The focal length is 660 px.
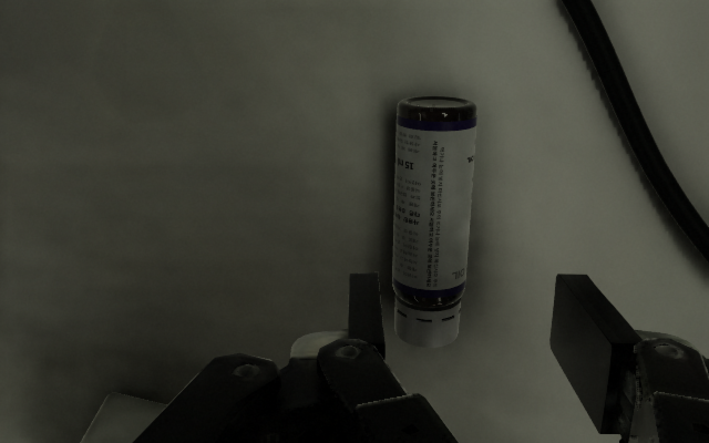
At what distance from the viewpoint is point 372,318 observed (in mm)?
140

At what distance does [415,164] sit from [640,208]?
8.4 centimetres

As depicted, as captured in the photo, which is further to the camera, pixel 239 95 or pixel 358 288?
pixel 239 95

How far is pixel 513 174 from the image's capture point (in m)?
0.215

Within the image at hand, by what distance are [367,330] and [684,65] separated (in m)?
0.141

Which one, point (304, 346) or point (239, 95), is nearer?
point (304, 346)

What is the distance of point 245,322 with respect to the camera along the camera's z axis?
0.232m

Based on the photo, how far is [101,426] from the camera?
221mm

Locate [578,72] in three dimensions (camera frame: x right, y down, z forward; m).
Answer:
(0.070, -0.046, 0.204)

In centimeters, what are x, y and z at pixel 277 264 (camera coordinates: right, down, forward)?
(-2.6, 1.5, 22.5)

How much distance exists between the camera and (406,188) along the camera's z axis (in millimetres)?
195

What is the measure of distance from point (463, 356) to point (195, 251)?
0.103 meters

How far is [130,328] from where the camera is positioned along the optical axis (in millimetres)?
232

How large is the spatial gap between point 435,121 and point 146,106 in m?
0.091

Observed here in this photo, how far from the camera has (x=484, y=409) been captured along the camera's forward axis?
0.247m

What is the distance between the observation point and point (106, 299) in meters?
0.228

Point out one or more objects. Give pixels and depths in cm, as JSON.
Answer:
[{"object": "bottle", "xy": [442, 253], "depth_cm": 19.8}]

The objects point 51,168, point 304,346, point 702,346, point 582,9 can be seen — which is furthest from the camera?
point 702,346
